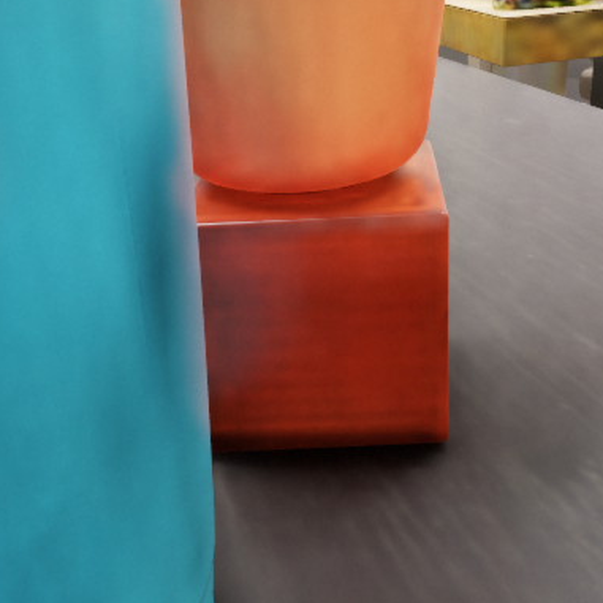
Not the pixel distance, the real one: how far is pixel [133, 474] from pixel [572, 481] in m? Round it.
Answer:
Around 0.09 m.
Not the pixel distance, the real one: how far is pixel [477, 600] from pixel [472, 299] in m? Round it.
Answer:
Around 0.10 m.
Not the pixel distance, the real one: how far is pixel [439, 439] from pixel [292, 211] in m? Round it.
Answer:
Around 0.05 m.
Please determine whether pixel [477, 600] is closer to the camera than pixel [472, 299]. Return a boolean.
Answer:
true
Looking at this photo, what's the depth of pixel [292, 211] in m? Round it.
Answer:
The camera is 0.14 m from pixel [292, 211].
